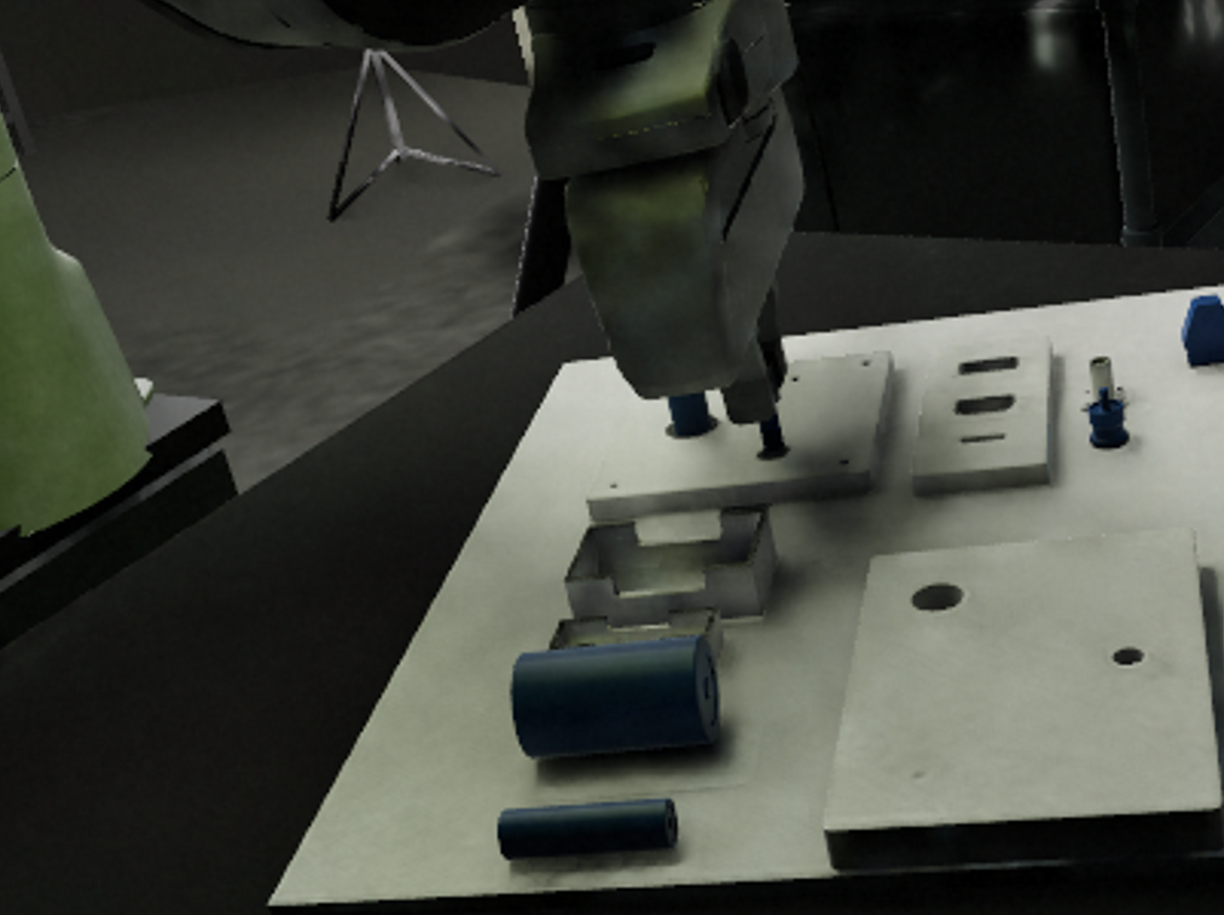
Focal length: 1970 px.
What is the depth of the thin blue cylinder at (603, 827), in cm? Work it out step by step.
True span ≈ 5.2 cm
Edges: (497, 834), (677, 823)
Apparent span = √((677 − 497)² + (834 − 823)²) = 180 px
Depth = focal length × true span / apparent span = 1970 × 5.2 / 180 = 56.9 cm
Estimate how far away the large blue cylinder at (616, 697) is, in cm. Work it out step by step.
True span ≈ 6.4 cm
Edges: (513, 708), (719, 687)
Apparent span = √((719 − 513)² + (708 − 687)²) = 207 px
Depth = focal length × true span / apparent span = 1970 × 6.4 / 207 = 60.9 cm
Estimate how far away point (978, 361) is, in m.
0.798
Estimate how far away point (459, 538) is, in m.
0.782
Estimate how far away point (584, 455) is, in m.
0.813
